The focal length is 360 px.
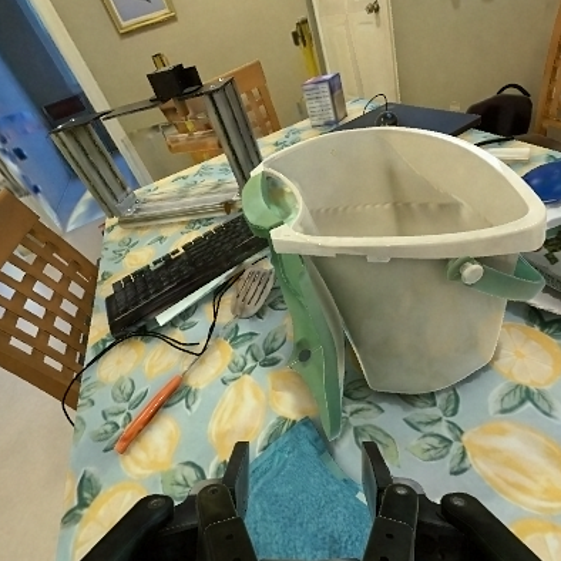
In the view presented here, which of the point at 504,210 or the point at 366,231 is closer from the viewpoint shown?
the point at 504,210

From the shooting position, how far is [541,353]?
37.4 centimetres

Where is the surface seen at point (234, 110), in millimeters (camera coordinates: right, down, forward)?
(-83, -327, 660)

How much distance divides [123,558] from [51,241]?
908 millimetres

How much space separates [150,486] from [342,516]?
0.21 metres

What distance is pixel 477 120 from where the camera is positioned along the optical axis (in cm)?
77.8

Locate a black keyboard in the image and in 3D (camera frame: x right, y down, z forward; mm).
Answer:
(182, 269), at (-169, -25, 655)

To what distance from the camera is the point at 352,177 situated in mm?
455

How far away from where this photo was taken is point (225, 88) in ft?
2.08

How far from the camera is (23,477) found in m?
1.44

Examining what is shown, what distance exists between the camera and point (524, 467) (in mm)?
312

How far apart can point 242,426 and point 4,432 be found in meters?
1.70

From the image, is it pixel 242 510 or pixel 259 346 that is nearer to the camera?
pixel 242 510

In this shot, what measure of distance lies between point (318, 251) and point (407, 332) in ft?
0.39

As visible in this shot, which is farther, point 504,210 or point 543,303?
point 543,303

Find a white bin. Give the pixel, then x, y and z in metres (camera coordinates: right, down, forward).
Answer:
(339, 242), at (0.042, -0.027, 0.237)

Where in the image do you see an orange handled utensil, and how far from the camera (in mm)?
(238, 312), 568 mm

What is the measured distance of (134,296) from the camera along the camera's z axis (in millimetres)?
641

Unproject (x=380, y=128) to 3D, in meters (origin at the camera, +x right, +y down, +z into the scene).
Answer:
(0.127, -0.190, 0.420)

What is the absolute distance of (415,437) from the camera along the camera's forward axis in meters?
0.36
